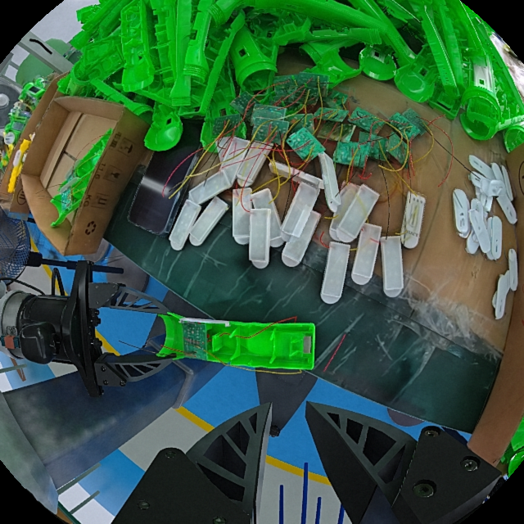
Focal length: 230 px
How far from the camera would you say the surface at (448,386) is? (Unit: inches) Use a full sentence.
The surface at (448,386) is at a depth of 6.8 inches.
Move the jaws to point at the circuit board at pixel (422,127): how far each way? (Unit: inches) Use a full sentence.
The sideways and vertical offset from the gripper's axis to the circuit board at pixel (422,127) is 6.7 inches to the right and 9.5 inches up.
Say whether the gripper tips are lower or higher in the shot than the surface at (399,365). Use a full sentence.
The gripper tips are lower in the shot.
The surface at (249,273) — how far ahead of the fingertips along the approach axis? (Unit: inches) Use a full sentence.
The remaining forward travel before the fingers are even with the surface at (249,273) is 5.0 inches.
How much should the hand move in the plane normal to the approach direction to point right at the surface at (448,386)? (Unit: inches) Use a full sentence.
To line the gripper up with the surface at (448,386), it should move 8.1 inches to the right and 2.3 inches down.
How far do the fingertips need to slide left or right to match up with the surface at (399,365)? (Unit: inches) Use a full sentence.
The off-center distance of the surface at (399,365) from the gripper centerline is 5.2 inches to the right.
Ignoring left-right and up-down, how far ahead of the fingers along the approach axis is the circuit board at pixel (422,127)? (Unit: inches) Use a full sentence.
The gripper's remaining advance to be level with the circuit board at pixel (422,127) is 2.3 inches.
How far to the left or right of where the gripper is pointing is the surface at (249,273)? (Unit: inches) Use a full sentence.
Centering the tool tip on the surface at (249,273) calls for a sideways translation of 1.0 inches to the left.
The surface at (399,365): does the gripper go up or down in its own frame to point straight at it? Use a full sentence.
To aim directly at the surface at (399,365), the end effector must shift, in its own frame, down.
